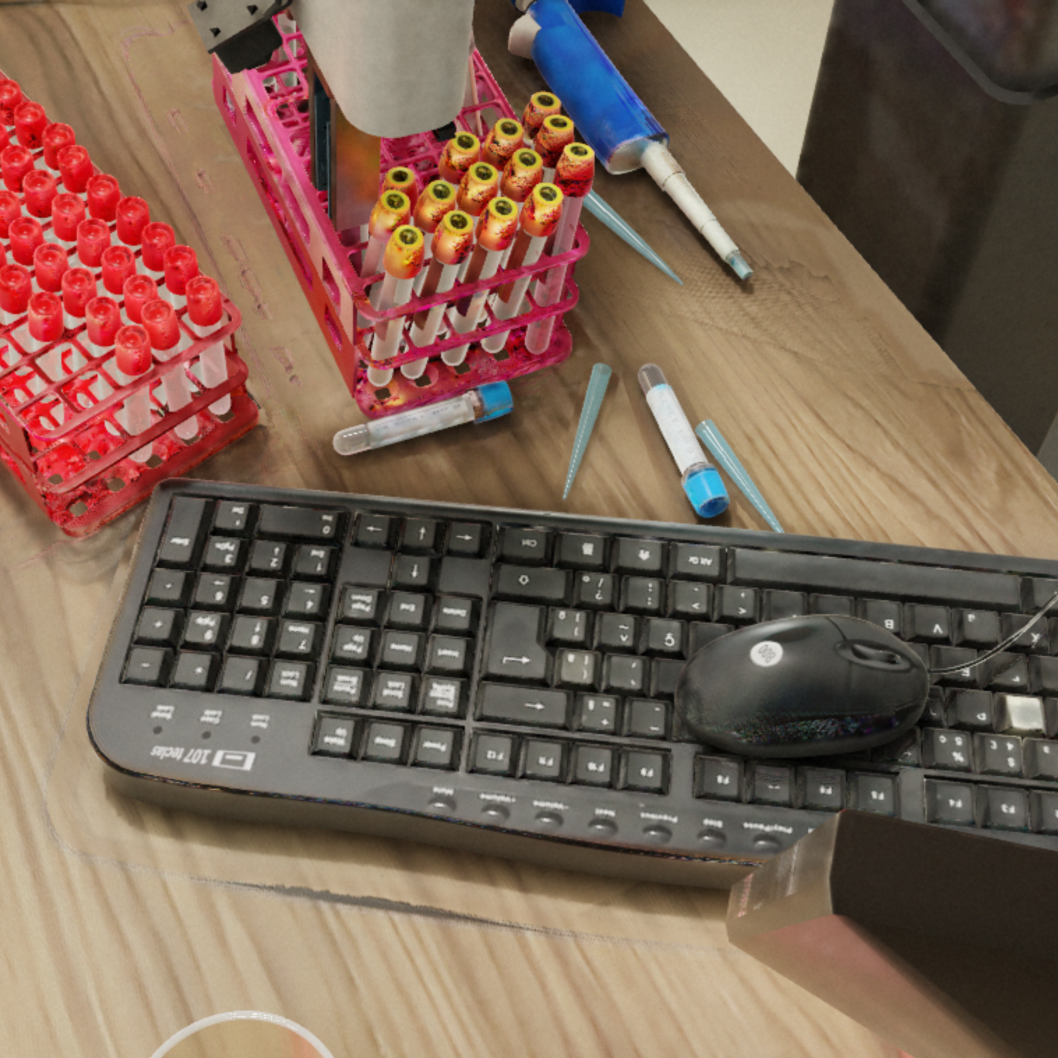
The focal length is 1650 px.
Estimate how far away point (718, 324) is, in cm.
78.0
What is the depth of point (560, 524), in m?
0.695
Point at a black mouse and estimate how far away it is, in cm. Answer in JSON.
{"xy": [792, 680], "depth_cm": 61.0}
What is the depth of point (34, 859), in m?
0.642
